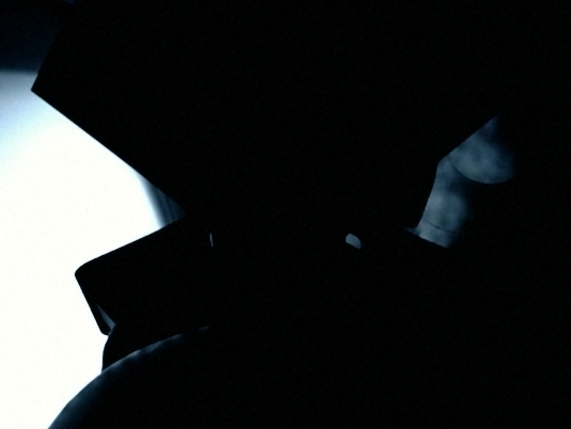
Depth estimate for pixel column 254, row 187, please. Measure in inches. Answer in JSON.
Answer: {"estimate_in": 6}
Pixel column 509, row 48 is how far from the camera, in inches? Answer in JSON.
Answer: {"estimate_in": 5}
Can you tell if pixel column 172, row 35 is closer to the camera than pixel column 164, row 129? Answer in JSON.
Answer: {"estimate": true}
